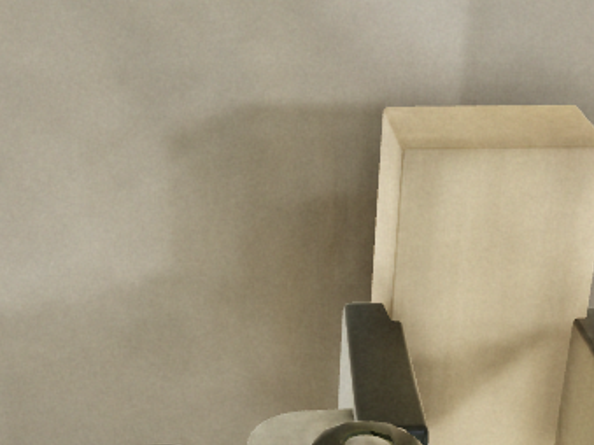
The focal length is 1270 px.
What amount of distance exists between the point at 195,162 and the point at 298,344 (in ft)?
0.113

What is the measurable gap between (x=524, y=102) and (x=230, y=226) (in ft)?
0.153

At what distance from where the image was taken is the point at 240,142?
0.602 feet

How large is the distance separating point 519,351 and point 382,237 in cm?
2.3

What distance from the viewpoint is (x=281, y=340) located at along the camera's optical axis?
0.650ft

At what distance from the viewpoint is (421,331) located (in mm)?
160

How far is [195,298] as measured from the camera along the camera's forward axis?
19.4cm

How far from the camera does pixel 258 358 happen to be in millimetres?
199

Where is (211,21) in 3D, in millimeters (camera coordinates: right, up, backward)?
(-12, 28, -176)

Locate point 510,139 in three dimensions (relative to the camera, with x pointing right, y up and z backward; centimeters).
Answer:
(2.6, 1.0, -15.2)

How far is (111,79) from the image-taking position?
179 mm

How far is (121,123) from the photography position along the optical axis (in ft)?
0.596

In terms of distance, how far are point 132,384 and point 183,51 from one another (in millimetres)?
56

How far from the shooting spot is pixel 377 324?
0.157 meters

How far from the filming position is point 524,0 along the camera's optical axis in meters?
0.175

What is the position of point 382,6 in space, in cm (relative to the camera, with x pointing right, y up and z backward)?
(1.2, 3.0, -17.5)
